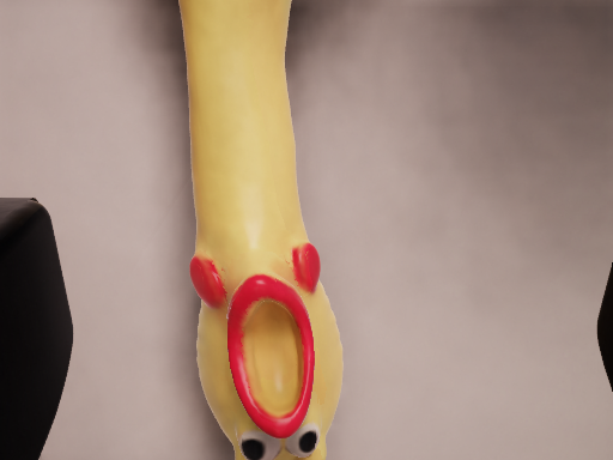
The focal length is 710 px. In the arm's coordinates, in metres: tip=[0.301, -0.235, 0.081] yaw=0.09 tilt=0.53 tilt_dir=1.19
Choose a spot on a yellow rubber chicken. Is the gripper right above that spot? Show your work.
Yellow rubber chicken: at (244, 319)
Going straight down, the gripper lands at: (228, 220)
Error right in the picture ≈ 0.001 m
Error up in the picture ≈ -0.020 m
Picture right, in the arm's axes = (cos(yaw), sin(yaw)) = (cos(0.09), sin(0.09)) = (0.996, 0.090)
Picture up, in the arm's axes = (-sin(yaw), cos(yaw)) = (-0.090, 0.996)
Move = error right × picture right + error up × picture up = 0.001 × (0.996, 0.090) + (-0.020) × (-0.090, 0.996) = (0.003, -0.020) m
Goal = tip + move = (0.301, -0.235) + (0.003, -0.020) = (0.304, -0.255) m
Length of the move = √(0.003² + (-0.020)²) = 0.02022 m
Lined up (within 0.02 m)? 0.02022 ≥ 0.02, so no
